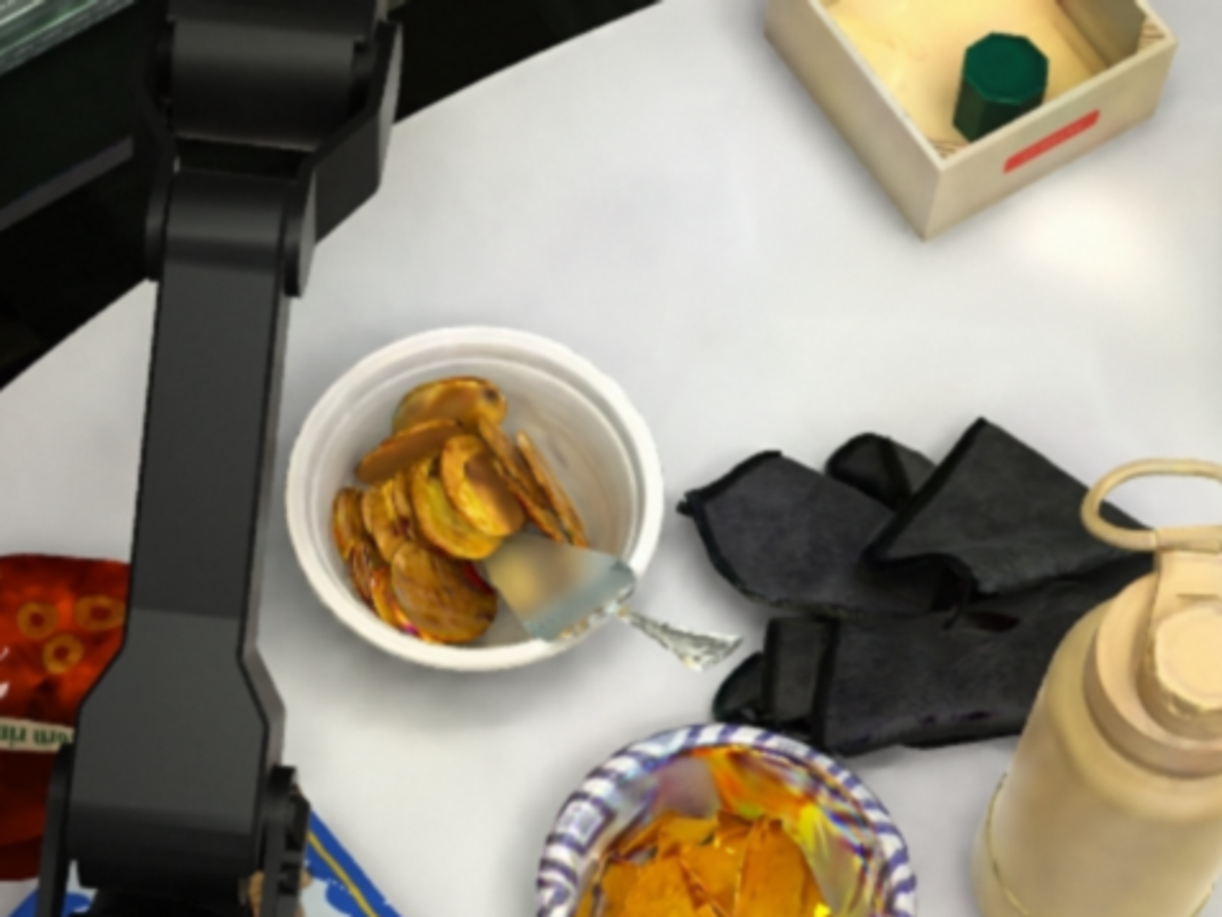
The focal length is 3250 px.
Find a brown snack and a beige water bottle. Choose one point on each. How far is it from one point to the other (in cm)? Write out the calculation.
Brown snack: at (444, 585), depth ≈ 135.4 cm
Beige water bottle: at (1131, 872), depth ≈ 118.8 cm
Offset in the image plane ≈ 28.1 cm
Depth offset = 135.4 - 118.8 = 16.6 cm
Total distance = sqrt(offset in the image plane^2 + depth offset^2) = sqrt(28.1^2 + 16.6^2) = 32.6 cm
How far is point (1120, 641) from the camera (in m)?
1.120
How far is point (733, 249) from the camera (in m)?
1.453
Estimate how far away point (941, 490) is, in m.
1.374
